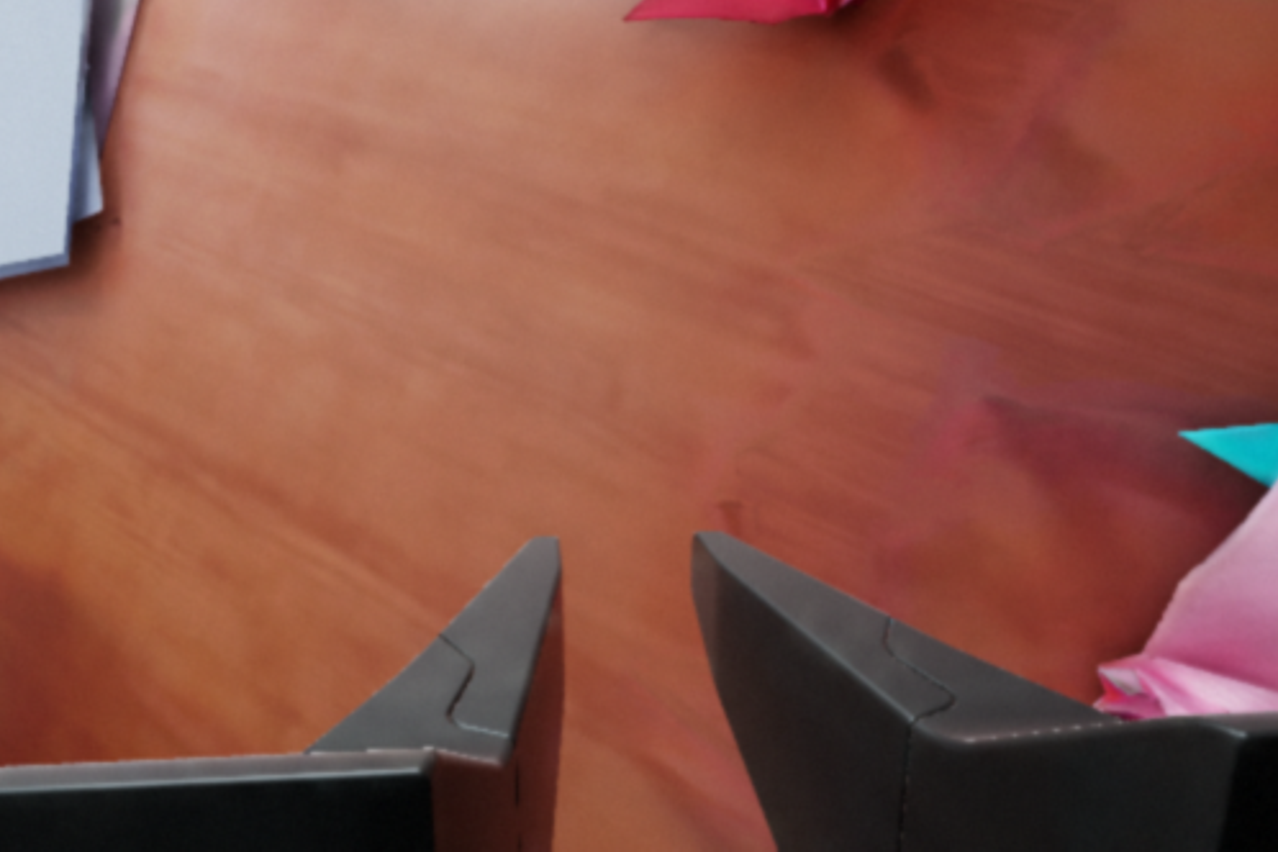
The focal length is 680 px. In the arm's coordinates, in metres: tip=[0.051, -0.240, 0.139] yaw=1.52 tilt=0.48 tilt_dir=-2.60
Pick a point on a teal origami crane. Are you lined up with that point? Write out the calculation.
Teal origami crane: pixel (1251, 455)
Going straight down, the gripper lands at: (679, 525)
Error right in the picture ≈ 0.126 m
Error up in the picture ≈ 0.014 m
Picture right, in the arm's axes = (cos(yaw), sin(yaw)) = (cos(1.52), sin(1.52)) = (0.051, 0.999)
Picture up, in the arm's axes = (-sin(yaw), cos(yaw)) = (-0.999, 0.051)
Move = error right · picture right + error up · picture up = 0.126 · (0.051, 0.999) + 0.014 · (-0.999, 0.051) = (-0.008, 0.127) m
New position = tip + move = (0.051, -0.240) + (-0.008, 0.127) = (0.043, -0.113) m
Distance to move = √((-0.008)² + 0.127²) = 0.127 m
Lined up (within 0.02 m)? 0.127 ≥ 0.02, so no
